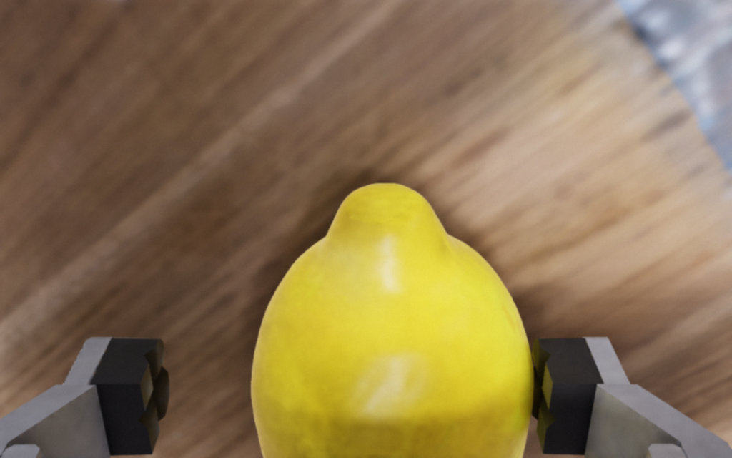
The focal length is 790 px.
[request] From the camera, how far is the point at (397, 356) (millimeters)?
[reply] The distance from the camera to the point at (397, 356) is 137 mm.
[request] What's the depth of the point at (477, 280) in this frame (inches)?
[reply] The point at (477, 280) lies at roughly 5.9 in from the camera.
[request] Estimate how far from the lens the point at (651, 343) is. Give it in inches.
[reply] The camera is separated from the point at (651, 343) by 7.8 in.
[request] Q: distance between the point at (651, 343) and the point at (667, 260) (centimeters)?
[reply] The actual distance between the point at (651, 343) and the point at (667, 260) is close to 2.4 cm.
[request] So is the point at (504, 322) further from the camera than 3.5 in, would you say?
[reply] yes
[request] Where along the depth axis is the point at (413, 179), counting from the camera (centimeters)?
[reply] From the lens, the point at (413, 179) is about 17.9 cm away.
